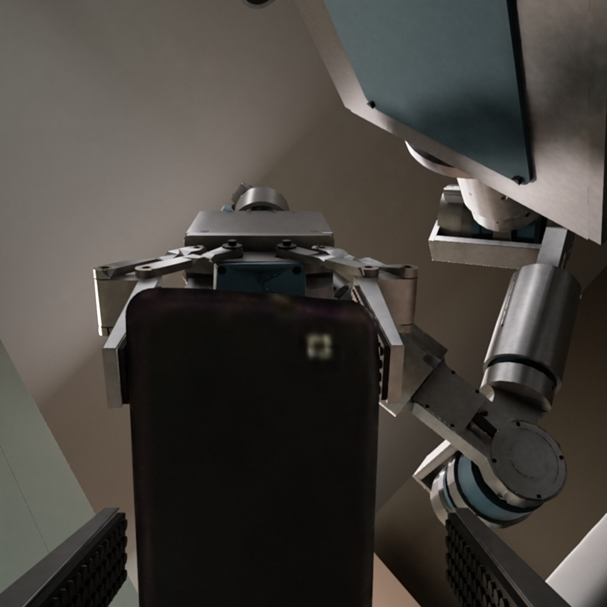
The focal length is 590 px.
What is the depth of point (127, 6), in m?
1.62
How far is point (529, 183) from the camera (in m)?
0.42
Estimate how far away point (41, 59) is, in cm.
155.5
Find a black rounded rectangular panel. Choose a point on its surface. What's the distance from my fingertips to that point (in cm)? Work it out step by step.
Where the fingertips would meet: pixel (288, 526), depth ≈ 18.7 cm
Black rounded rectangular panel: pixel (270, 405), depth ≈ 19.5 cm
Forward = object depth - fingertip depth = 19.5 - 18.7 = 0.8 cm
Right of the fingertips ≈ -0.6 cm
Down from the fingertips ≈ -3.7 cm
Total distance = √(forward² + right² + down²) = √(0.8² + (-0.6)² + (-3.7)²) = 3.8 cm
